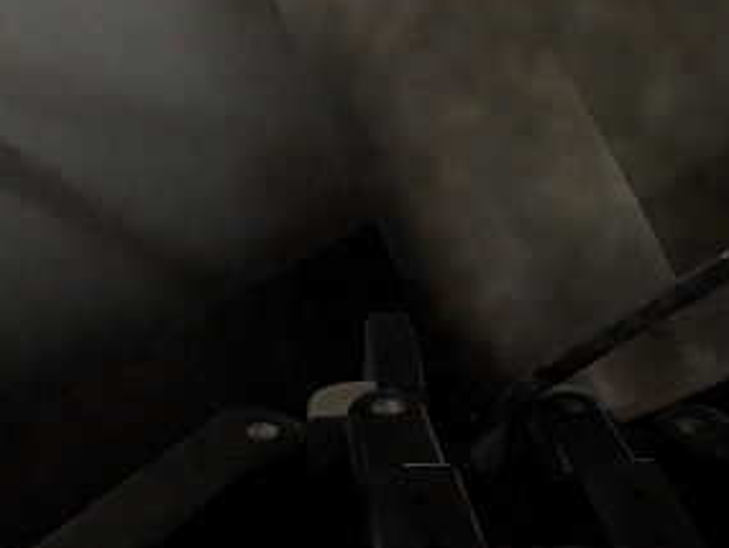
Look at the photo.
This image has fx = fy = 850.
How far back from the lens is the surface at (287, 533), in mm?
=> It's roughly 119 millimetres from the lens.
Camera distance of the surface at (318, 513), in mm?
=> Close to 121 millimetres.
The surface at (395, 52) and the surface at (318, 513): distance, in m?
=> I get 0.078 metres.
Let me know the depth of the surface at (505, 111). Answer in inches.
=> The depth is 4.9 inches.
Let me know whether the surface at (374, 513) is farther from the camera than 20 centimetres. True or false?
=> false
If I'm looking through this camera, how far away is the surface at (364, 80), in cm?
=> It's 15.6 centimetres away.
